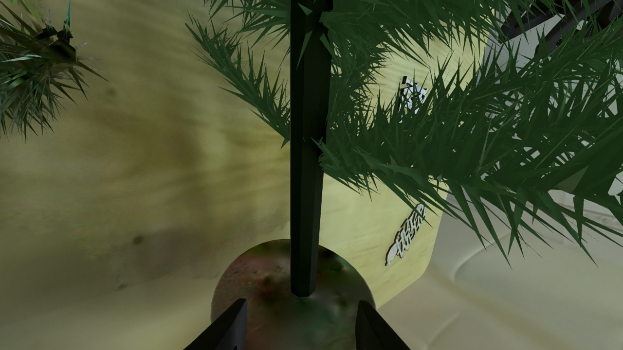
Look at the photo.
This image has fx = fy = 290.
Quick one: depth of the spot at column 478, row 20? ~58 millimetres
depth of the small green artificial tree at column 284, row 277 ~137 millimetres
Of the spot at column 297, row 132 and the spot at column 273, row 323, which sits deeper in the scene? the spot at column 273, row 323
